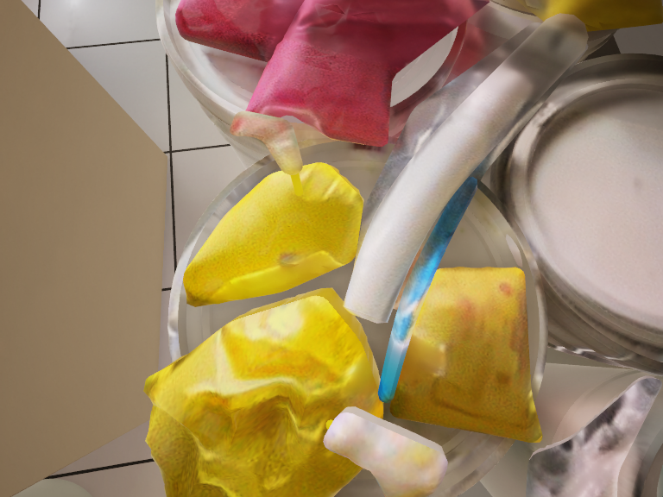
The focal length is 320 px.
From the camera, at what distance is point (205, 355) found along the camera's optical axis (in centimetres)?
23.5

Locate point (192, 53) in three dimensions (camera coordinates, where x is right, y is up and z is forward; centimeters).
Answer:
(-14.3, 20.1, 33.6)

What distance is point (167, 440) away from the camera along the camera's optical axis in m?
0.225

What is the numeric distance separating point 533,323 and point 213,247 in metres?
0.284

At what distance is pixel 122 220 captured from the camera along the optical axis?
1.779 ft

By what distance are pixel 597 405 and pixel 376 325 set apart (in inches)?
10.80

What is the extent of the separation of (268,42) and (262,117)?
0.344 feet

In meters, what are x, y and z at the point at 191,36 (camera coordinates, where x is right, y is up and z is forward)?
(-0.129, 0.194, 0.298)

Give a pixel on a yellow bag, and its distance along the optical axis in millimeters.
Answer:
[292, 242], 266 millimeters

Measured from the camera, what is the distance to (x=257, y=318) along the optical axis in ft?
0.811

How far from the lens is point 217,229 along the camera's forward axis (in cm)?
27.4

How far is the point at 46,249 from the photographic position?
15.24 inches

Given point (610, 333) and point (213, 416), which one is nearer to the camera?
point (213, 416)

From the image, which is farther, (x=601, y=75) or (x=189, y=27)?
(x=601, y=75)

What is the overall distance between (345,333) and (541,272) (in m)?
0.202

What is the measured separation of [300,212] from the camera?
26.7cm

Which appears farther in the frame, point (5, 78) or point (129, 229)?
point (129, 229)

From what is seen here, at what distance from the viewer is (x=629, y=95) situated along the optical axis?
0.355 meters
